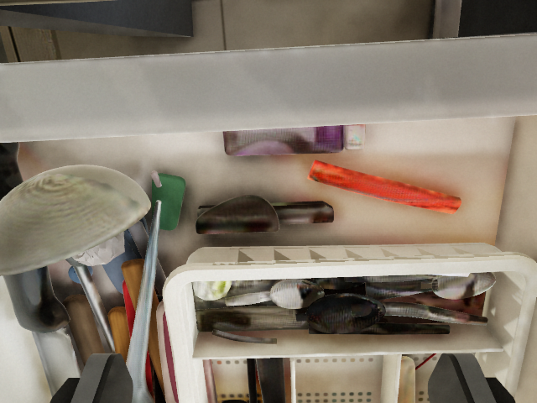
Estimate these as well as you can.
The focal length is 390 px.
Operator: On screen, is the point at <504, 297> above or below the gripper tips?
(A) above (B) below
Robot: (A)
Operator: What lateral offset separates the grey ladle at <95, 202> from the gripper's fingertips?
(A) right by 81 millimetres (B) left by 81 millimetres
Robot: (B)
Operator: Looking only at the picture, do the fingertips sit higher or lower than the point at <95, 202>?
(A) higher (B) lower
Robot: (B)
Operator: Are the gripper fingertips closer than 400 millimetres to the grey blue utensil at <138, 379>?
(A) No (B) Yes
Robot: (B)
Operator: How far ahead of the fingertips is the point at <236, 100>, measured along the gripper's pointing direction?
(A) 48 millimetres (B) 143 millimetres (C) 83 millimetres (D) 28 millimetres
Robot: (D)
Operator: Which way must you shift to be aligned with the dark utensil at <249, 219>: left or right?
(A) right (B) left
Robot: (B)
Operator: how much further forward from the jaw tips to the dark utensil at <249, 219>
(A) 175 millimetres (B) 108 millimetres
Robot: (B)
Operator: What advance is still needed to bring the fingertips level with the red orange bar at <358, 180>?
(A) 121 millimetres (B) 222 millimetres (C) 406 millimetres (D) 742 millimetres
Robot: (A)
